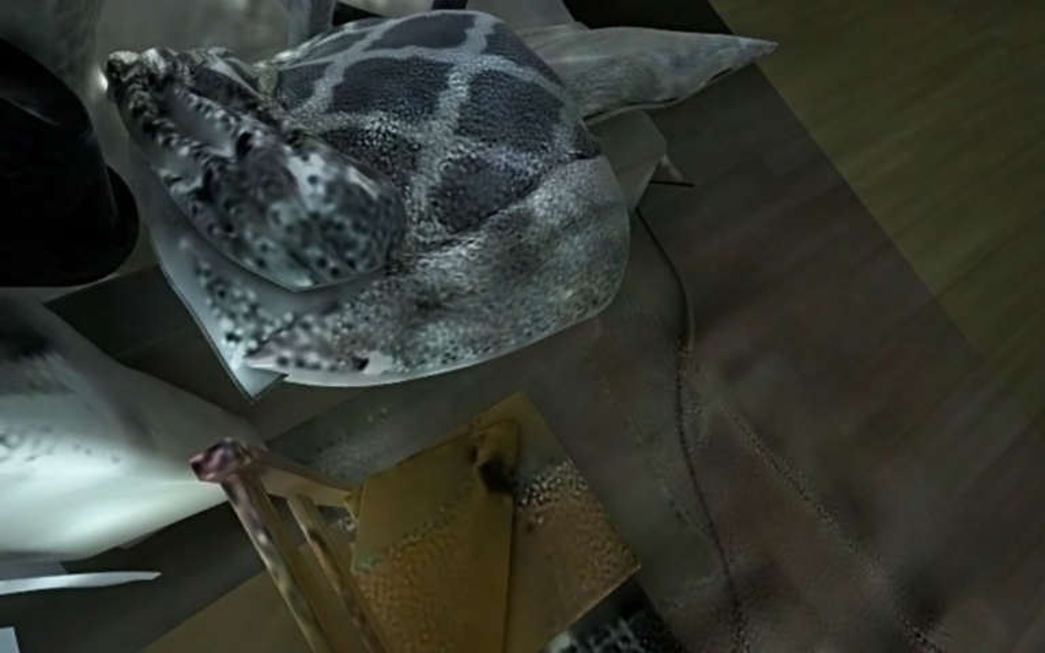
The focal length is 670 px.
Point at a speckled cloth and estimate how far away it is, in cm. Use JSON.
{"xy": [212, 104], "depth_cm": 49.9}
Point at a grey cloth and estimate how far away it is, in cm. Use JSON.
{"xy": [627, 60], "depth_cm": 68.8}
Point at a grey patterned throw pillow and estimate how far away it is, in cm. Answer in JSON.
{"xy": [487, 216], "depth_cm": 54.9}
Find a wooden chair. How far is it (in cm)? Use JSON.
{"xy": [502, 509], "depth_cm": 83.0}
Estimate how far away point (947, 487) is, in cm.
152.4
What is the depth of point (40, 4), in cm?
43.9
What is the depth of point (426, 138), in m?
0.545
